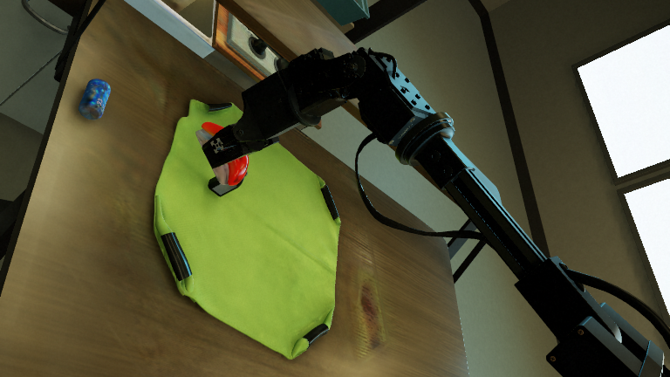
Question: Would the spot at column 117, row 350 be farther from the viewpoint than the spot at column 136, row 194? (Y/N)
Answer: N

Question: From where this photo was taken, how far away is the blue cylinder at pixel column 91, row 107?
Answer: The depth is 52.6 centimeters.

Question: Can you tell how far the spot at column 0, row 106 is from the camera?
Answer: That's 119.3 centimeters.

Question: Is the spot at column 428, row 275 nearer than 150 centimeters to the camera or not? (Y/N)
Answer: Y

Question: Identify the one closer to the camera: the spot at column 101, row 33 or the spot at column 332, row 332.
Answer: Going with the spot at column 101, row 33.

Question: How far from the camera would you say the spot at column 151, row 353 is?
Answer: Looks like 50.2 centimeters.

